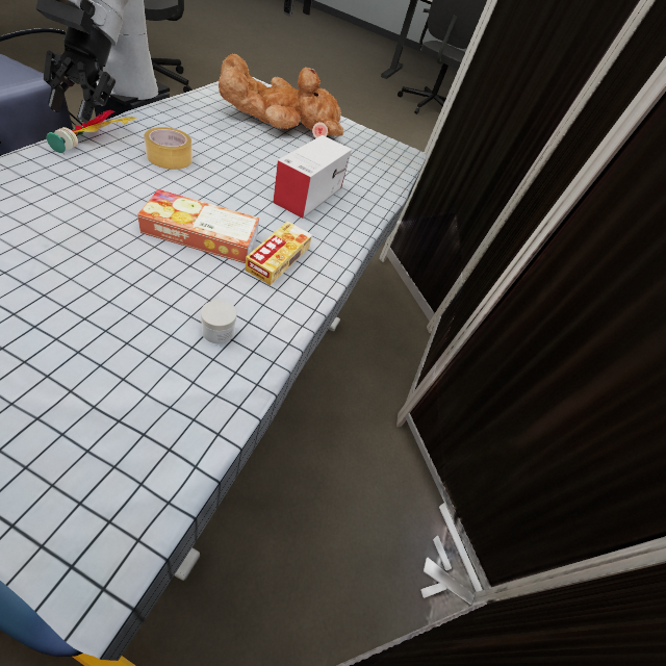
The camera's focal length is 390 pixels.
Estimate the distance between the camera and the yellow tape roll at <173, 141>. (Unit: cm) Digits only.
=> 91.4
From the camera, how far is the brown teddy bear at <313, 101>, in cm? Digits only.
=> 107.5
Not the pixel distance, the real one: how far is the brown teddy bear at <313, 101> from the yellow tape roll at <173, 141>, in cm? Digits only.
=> 40.5
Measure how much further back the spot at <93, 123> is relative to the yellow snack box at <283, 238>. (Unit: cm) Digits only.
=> 11.7
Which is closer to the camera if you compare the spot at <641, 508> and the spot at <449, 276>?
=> spot at <641, 508>
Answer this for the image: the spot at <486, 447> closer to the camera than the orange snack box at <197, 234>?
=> No
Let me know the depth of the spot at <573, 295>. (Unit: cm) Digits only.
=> 77.4
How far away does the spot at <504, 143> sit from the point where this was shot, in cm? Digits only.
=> 131.7
